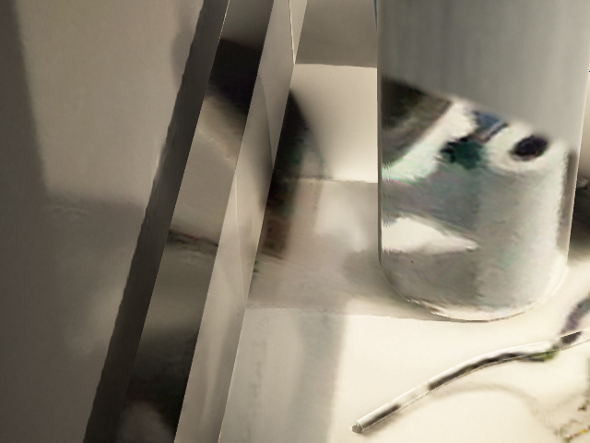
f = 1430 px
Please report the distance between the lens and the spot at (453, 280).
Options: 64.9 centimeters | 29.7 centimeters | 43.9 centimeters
43.9 centimeters
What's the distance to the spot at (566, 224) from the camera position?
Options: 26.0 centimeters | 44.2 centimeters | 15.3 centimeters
44.2 centimeters
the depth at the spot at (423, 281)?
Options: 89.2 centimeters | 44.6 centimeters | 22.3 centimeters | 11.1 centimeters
44.6 centimeters
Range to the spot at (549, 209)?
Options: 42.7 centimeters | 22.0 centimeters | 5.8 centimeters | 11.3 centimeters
42.7 centimeters
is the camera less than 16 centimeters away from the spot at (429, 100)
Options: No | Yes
No
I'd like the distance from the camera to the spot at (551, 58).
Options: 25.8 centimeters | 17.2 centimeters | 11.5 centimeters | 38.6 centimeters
38.6 centimeters
